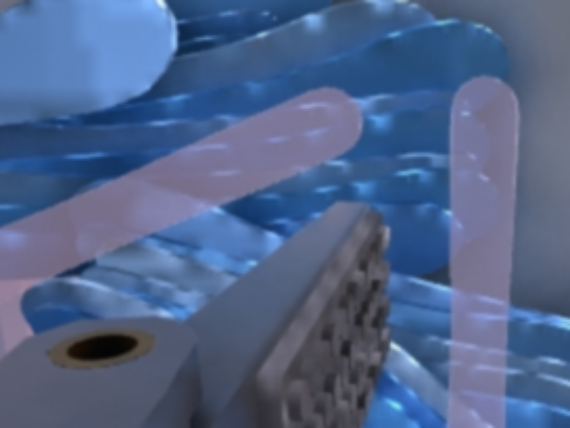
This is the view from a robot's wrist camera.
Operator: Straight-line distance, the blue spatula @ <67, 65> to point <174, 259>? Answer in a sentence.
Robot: I'd say 41 millimeters.
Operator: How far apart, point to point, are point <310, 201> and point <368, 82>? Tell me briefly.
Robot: Approximately 29 millimeters.
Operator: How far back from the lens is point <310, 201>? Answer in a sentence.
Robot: It's about 174 millimeters away.
